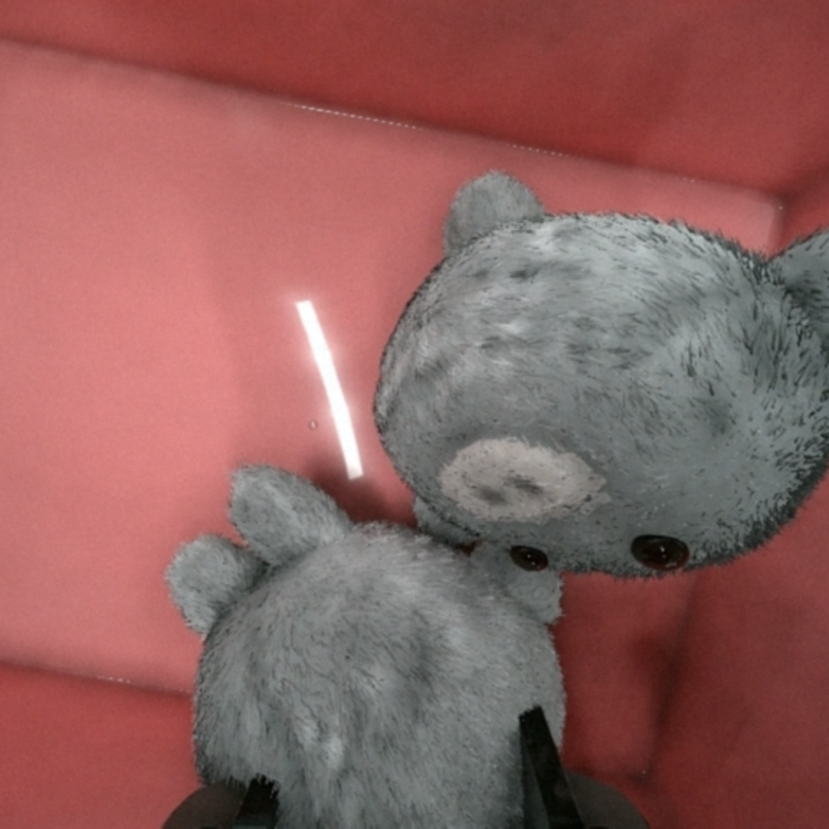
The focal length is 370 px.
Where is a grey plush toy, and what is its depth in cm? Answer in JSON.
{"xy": [406, 675], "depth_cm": 7.6}
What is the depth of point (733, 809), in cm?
11.2
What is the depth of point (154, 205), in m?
0.131
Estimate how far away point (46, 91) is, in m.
0.130
